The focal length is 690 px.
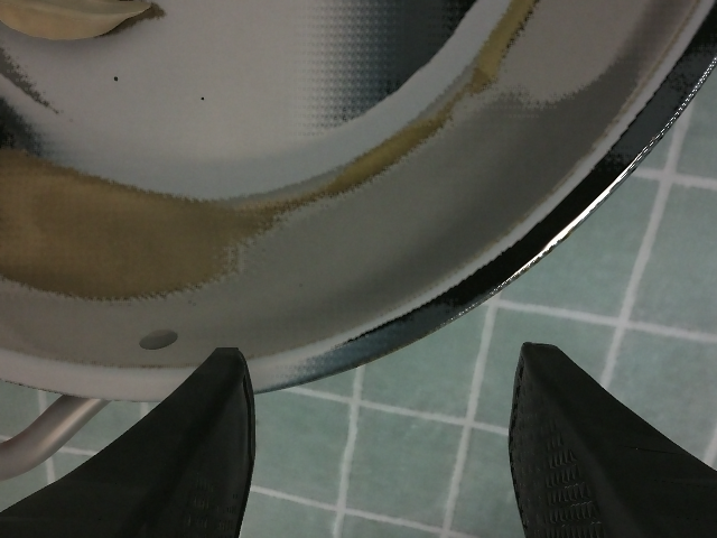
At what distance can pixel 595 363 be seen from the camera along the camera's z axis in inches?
8.56

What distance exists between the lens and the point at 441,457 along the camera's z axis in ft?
0.794

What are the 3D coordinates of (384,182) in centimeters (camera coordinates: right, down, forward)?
(0.7, -2.4, 19.2)

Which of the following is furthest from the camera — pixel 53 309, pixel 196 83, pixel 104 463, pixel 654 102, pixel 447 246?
pixel 196 83

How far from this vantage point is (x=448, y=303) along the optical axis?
0.455 ft

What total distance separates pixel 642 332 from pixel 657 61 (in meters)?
0.113

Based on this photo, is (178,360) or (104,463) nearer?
(104,463)

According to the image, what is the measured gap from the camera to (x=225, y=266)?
0.195m

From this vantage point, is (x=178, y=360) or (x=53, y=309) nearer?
(x=178, y=360)

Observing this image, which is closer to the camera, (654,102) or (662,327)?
(654,102)

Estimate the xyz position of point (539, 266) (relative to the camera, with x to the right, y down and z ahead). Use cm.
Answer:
(5.4, -0.1, 20.8)

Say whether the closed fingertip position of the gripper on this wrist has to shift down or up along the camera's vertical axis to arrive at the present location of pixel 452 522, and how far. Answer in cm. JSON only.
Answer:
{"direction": "down", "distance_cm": 7.1}

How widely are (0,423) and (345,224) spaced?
17.0 cm

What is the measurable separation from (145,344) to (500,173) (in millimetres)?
94

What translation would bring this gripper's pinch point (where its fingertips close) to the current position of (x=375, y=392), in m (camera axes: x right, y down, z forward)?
(0.003, 0.021, 0.118)

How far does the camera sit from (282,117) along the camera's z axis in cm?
20.6

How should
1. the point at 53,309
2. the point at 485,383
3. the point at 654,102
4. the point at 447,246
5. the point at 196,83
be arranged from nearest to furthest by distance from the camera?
the point at 654,102, the point at 447,246, the point at 53,309, the point at 196,83, the point at 485,383

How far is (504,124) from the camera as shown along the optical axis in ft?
0.558

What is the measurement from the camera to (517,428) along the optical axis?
11.2cm

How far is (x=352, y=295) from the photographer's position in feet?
0.533

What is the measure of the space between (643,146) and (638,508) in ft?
0.245

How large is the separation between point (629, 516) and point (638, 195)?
5.71 inches

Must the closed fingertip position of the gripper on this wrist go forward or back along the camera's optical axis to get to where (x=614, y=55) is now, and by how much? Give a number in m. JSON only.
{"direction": "forward", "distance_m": 0.025}

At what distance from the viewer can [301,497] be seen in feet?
0.844

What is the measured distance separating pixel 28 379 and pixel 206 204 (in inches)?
2.88

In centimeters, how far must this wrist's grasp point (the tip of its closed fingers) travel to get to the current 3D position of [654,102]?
6.9

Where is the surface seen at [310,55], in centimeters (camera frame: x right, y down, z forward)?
(-1.4, -6.1, 19.8)
